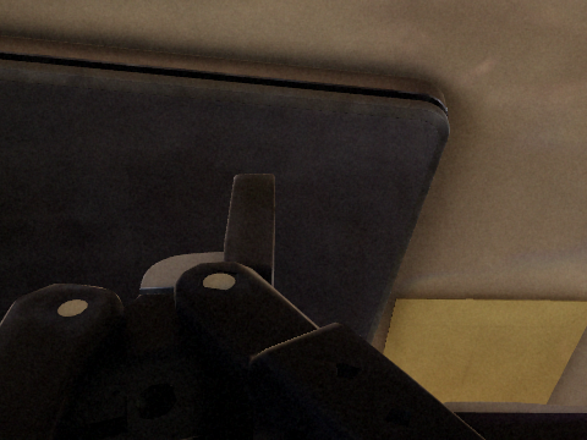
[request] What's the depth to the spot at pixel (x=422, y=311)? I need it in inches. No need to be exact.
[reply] 13 inches.
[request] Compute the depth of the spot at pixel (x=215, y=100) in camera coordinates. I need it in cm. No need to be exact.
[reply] 24 centimeters.
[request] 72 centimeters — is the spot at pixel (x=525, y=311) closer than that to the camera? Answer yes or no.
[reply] Yes.
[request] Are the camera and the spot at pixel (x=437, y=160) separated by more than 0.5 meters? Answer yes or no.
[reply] No.
